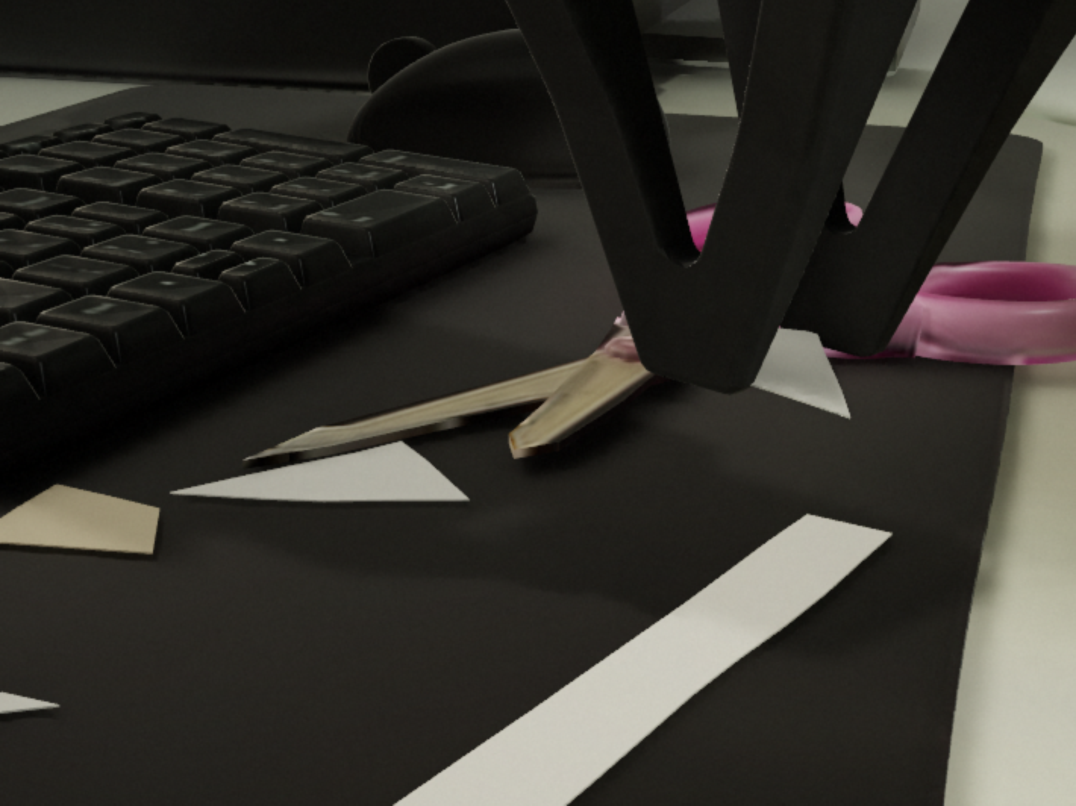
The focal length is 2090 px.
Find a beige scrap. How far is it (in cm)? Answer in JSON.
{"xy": [90, 523], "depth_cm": 27.6}
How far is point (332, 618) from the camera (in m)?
0.25
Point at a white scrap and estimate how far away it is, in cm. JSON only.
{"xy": [805, 368], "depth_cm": 24.8}
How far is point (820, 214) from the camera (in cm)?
22.8
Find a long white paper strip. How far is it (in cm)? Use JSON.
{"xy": [676, 662], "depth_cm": 24.1}
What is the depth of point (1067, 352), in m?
0.38
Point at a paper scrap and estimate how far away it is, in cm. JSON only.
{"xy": [346, 474], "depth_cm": 29.9}
